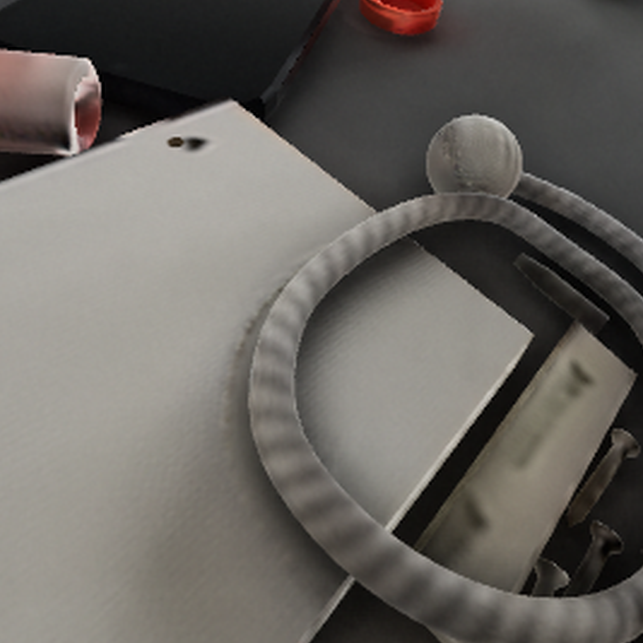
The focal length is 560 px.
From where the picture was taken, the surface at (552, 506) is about 0.111 m away.
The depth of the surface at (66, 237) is 0.130 m.
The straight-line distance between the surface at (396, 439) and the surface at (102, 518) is 0.044 m.
